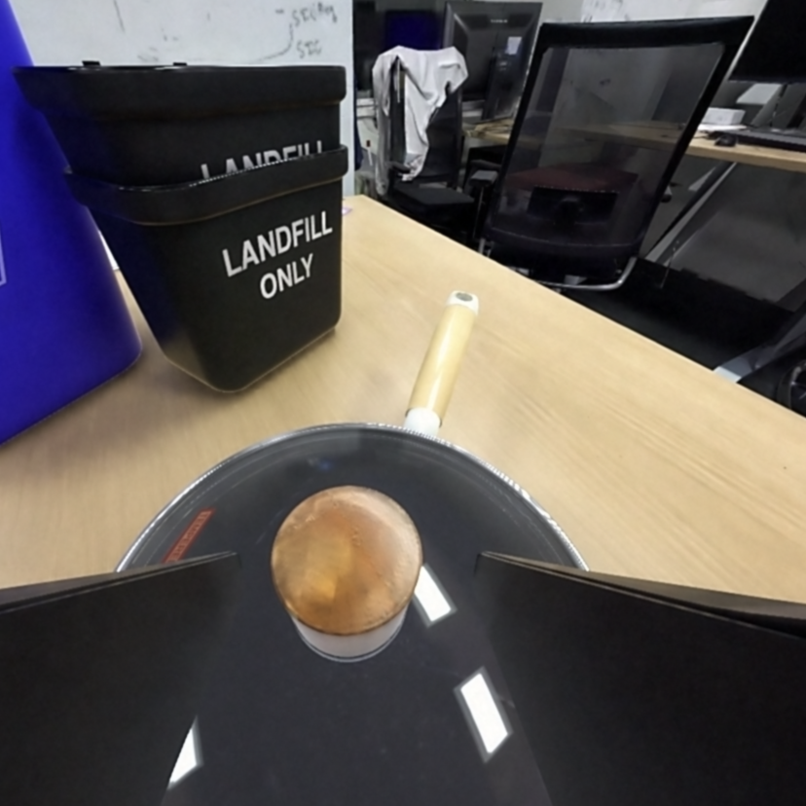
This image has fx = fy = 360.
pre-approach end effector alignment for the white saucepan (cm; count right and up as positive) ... 4, 0
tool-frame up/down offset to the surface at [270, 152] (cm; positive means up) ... 13
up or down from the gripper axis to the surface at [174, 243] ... up
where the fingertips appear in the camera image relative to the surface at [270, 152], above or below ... below
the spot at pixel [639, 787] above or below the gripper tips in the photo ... below
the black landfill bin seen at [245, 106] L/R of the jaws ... left
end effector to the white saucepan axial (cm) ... 13
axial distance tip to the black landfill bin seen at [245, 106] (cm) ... 19
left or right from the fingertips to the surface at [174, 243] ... left
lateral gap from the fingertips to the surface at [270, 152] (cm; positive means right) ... -6
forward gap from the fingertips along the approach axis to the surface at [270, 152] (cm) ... 22
